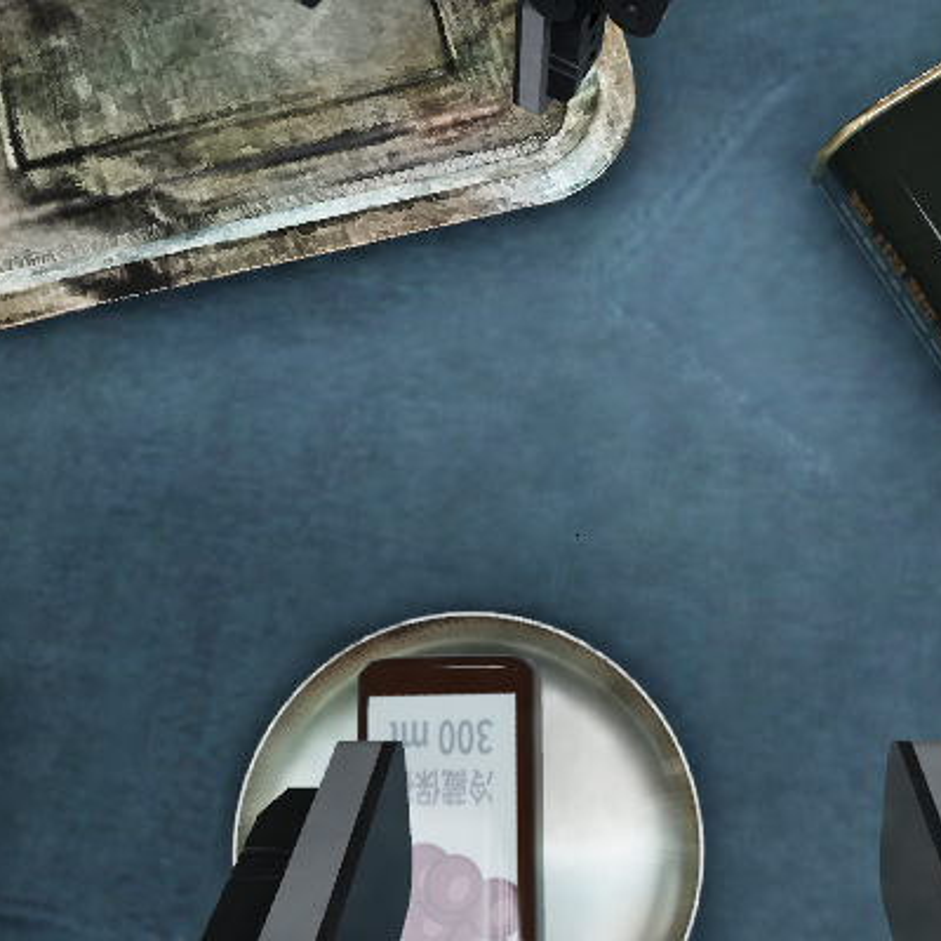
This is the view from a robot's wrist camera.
aim check on the point at column 464, row 85, tolerance 0.05 m
Answer: No.
Distance and direction, both horizontal and vertical, from the gripper's aim to the point at column 67, row 208? Roughly is fine.
Answer: 0.18 m to the left / 0.02 m up.
How far ahead of the fingertips is the point at column 464, row 85, measured along the gripper's pointing direction? Roughly is fine.
Answer: Roughly 0.32 m.
